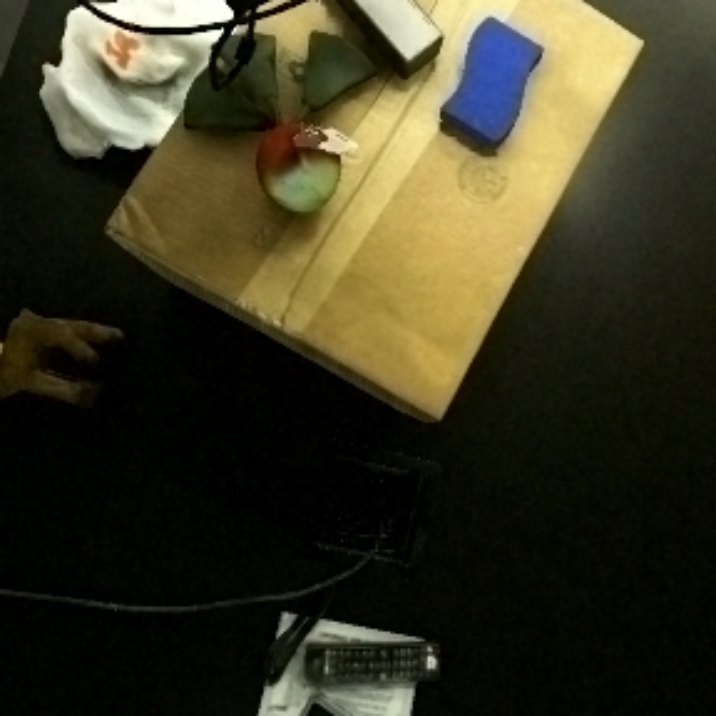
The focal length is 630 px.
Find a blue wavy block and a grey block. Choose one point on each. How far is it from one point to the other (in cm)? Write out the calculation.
Blue wavy block: pixel (495, 53), depth: about 61.8 cm
Grey block: pixel (403, 50), depth: about 59.6 cm
Difference across the image: about 9.0 cm
Depth difference = 61.8 - 59.6 = 2.2 cm
Total distance = sqrt(difference across the image^2 + depth difference^2) = sqrt(9.0^2 + 2.2^2) = 9.3 cm
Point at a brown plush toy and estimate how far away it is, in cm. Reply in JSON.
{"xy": [23, 344], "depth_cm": 73.8}
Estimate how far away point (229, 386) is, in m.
0.82
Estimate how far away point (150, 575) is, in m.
0.79
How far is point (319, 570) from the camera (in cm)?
81.7
